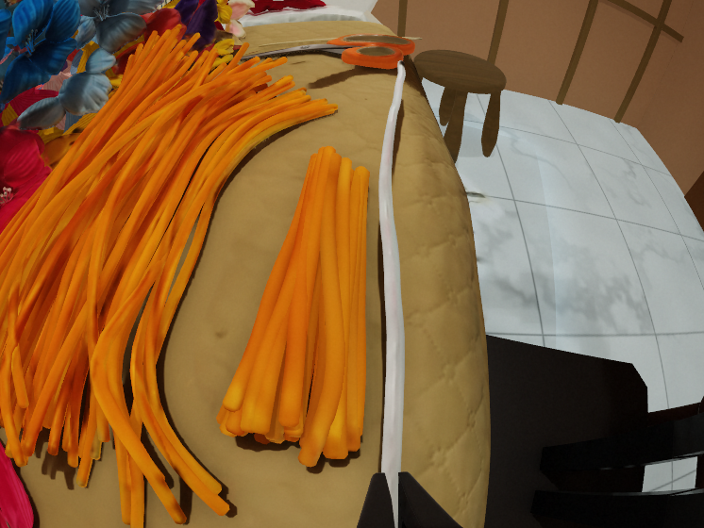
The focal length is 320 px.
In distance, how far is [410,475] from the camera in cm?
7.3

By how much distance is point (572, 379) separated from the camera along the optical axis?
0.584 meters

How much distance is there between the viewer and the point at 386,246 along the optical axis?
11.6 cm

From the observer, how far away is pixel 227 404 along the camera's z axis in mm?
93

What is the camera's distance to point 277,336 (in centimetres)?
10.9

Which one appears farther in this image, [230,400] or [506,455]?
[506,455]

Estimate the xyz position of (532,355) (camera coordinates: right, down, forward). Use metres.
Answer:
(0.405, 0.207, 0.623)

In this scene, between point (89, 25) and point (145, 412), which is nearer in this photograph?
point (145, 412)

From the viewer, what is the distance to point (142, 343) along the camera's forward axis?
122mm

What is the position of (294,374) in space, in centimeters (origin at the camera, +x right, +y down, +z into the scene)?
(-1.9, 3.7, 10.1)

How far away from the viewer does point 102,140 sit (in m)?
0.151

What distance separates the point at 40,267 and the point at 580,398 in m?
0.870

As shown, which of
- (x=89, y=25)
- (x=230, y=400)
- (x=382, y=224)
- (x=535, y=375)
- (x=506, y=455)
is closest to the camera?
(x=230, y=400)

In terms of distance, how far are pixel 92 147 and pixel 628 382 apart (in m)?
1.025

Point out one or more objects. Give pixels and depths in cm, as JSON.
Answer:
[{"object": "blue flower", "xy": [59, 46], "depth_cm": 13.8}, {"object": "orange handled scissors", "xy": [392, 48], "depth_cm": 28.6}, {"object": "thin white rod", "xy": [384, 188], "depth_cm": 13.2}]

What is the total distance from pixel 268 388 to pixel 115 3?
368 mm

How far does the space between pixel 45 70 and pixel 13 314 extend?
19.8 centimetres

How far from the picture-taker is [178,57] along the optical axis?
19.9cm
